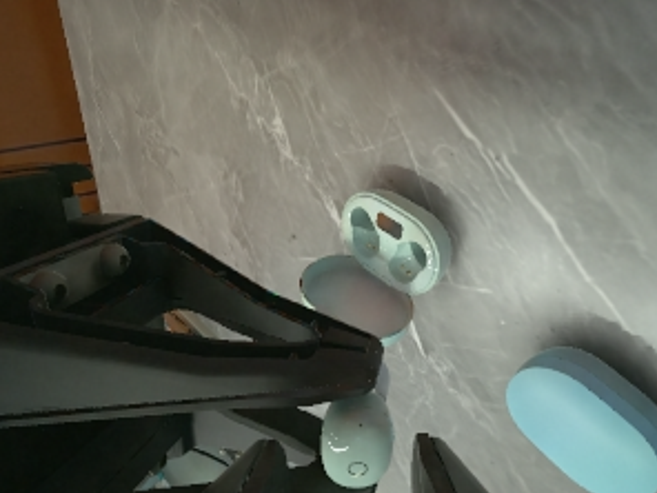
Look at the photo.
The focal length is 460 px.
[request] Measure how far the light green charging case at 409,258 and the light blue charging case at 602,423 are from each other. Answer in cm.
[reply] The distance separating the light green charging case at 409,258 and the light blue charging case at 602,423 is roughly 10.2 centimetres.
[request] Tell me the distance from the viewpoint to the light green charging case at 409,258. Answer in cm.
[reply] The distance from the camera to the light green charging case at 409,258 is 21.6 centimetres.
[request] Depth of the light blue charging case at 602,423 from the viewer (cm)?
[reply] The distance from the camera to the light blue charging case at 602,423 is 15.1 centimetres.
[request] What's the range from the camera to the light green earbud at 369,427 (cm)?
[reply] The light green earbud at 369,427 sits 8.7 centimetres from the camera.
